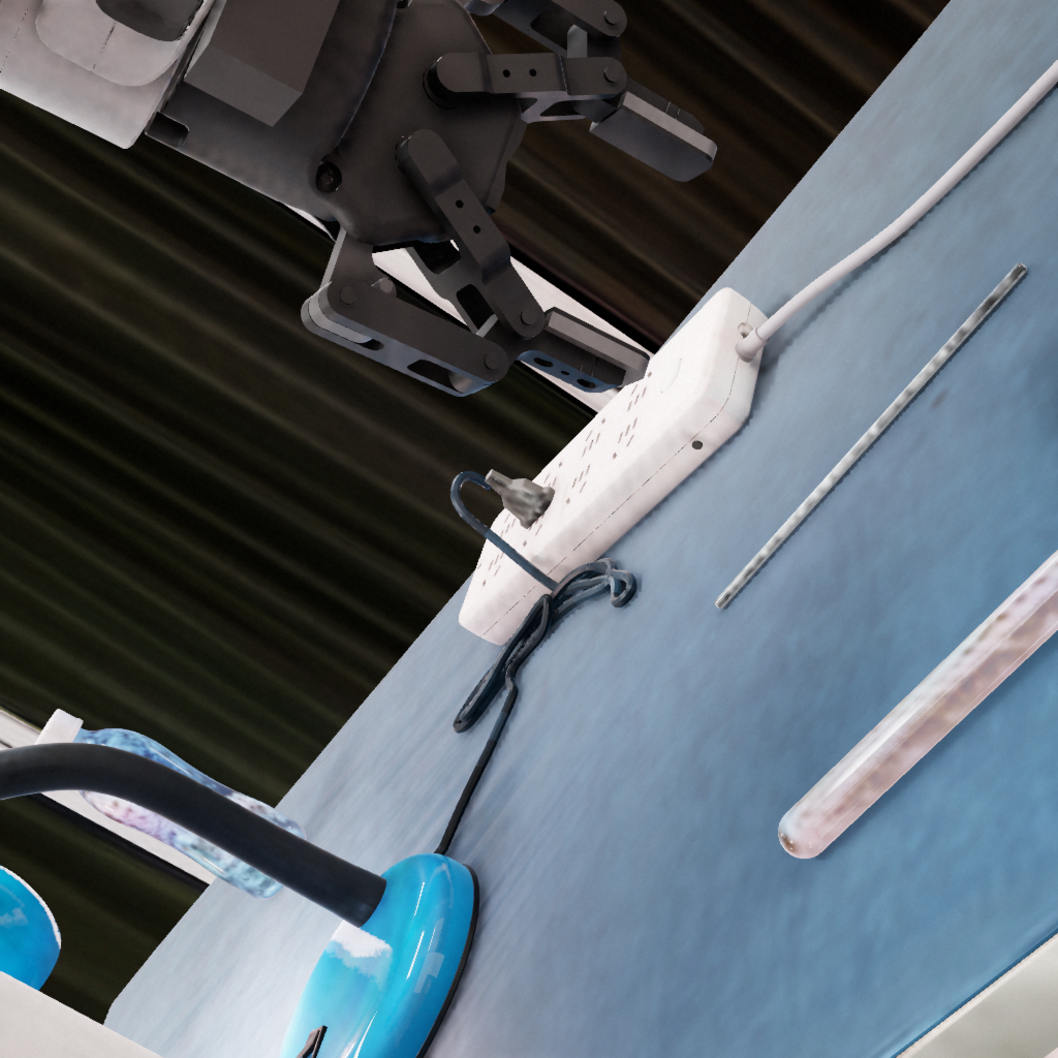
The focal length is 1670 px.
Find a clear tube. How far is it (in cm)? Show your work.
Location: (1033, 613)
Opposite edges: (912, 690), (951, 730)
Apparent span = √((951 - 912)² + (730 - 690)²) = 56 px
Physical span ≈ 1.5 cm
Depth = focal length × physical span / apparent span = 1670 × 1.5 / 56 = 44.7 cm
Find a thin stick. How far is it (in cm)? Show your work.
Location: (750, 570)
Opposite edges: (716, 606), (1023, 265)
Apparent span = √((1023 - 716)² + (606 - 265)²) = 459 px
Physical span ≈ 17.6 cm
Depth = focal length × physical span / apparent span = 1670 × 17.6 / 459 = 64.0 cm
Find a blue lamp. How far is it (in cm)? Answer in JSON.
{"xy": [413, 931], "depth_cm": 70.5}
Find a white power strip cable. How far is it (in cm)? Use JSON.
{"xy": [905, 220], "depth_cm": 72.9}
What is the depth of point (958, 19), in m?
0.841
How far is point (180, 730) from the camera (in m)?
1.363
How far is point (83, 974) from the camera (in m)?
1.460
